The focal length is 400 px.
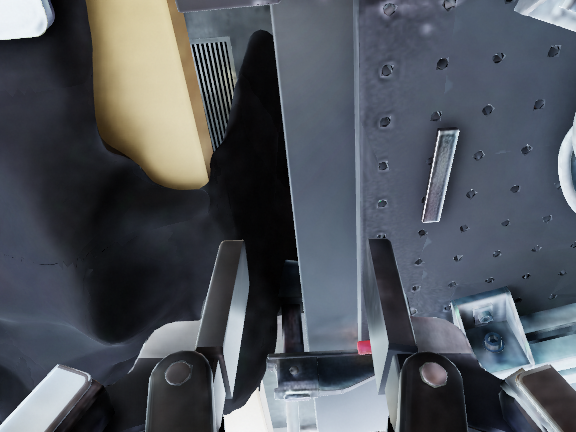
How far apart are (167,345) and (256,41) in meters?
0.49

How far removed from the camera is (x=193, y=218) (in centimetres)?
22.7

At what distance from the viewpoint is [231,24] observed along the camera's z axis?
0.86 m

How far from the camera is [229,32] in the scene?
875mm

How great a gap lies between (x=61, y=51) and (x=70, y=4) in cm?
1.9

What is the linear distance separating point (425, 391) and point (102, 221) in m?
0.18

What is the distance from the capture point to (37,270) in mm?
209

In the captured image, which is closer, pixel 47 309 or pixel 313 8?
pixel 313 8

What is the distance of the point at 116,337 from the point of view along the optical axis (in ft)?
0.70

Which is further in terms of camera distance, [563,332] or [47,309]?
[563,332]

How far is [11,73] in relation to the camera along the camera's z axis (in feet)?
0.55

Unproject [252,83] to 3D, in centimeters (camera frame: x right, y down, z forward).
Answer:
(-3.5, -13.2, 40.2)

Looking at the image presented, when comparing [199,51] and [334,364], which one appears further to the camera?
[199,51]

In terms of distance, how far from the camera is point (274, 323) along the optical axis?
326mm

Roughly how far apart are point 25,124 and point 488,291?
288 mm

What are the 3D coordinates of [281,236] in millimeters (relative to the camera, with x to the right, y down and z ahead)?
(-6, 20, 398)

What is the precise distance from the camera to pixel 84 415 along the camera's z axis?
7.4cm
